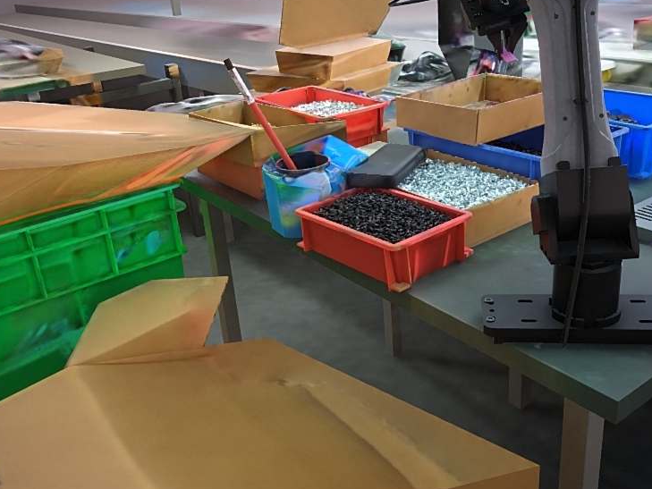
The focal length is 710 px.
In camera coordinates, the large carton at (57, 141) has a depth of 111.4 centimeters.
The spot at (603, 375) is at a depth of 64.3 centimeters.
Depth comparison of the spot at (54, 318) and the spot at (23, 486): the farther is the spot at (54, 318).
